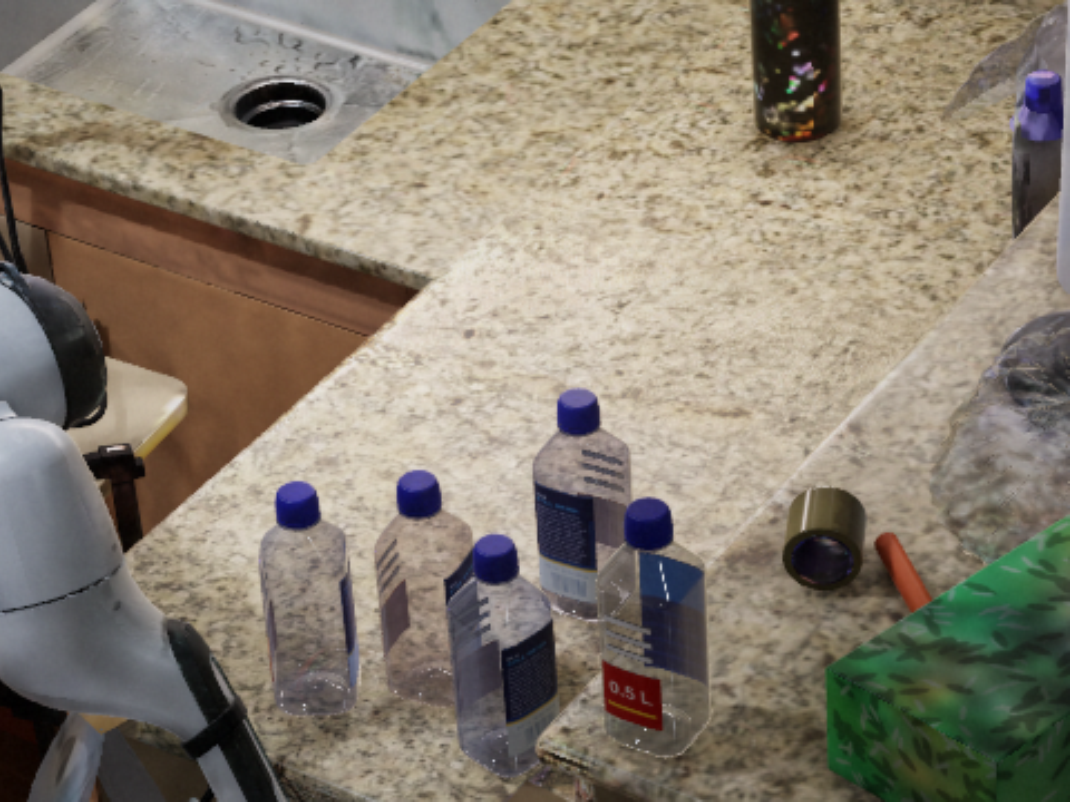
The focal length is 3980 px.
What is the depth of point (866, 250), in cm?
325.9
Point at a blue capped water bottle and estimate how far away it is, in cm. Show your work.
Pixel: (295, 642)
Edge pixels: (265, 622), (354, 613)
Size in pixels = sqrt((354 - 265)**2 + (622 - 613)**2) = 89 px
True size ~ 6.3 cm
Distance from the camera = focal length * true size / size in pixels = 3980 * 6.3 / 89 = 281.7 cm
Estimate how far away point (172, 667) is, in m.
2.636
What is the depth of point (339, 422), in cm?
312.4
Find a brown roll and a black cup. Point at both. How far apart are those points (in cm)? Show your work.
Brown roll: pixel (828, 513), depth ~ 270.1 cm
Black cup: pixel (794, 110), depth ~ 337.7 cm
Gap in the image plane ~ 32.7 cm
Depth gap = 337.7 - 270.1 = 67.6 cm
Total distance = sqrt(gap in the image plane**2 + depth gap**2) = sqrt(32.7**2 + 67.6**2) = 75.1 cm
